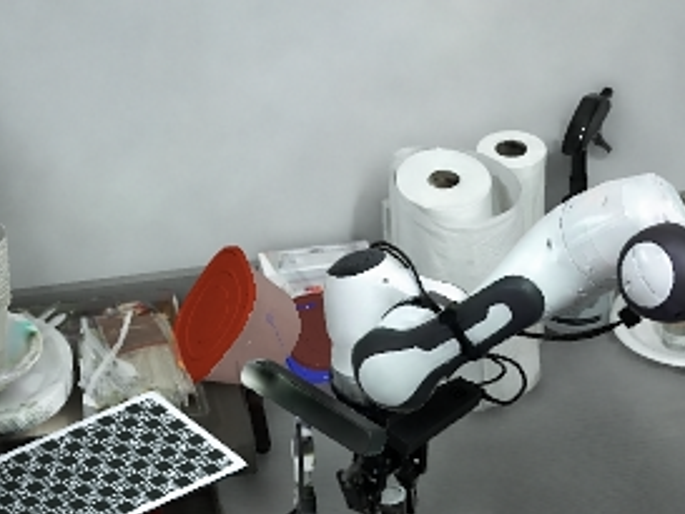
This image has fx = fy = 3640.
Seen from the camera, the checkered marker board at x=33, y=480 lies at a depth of 4.27m.
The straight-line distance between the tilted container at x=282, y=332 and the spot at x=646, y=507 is 0.50m.
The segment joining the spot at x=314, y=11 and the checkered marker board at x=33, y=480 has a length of 0.69m.
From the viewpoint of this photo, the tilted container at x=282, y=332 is 4.48m away.
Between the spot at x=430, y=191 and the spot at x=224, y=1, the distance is 0.34m.
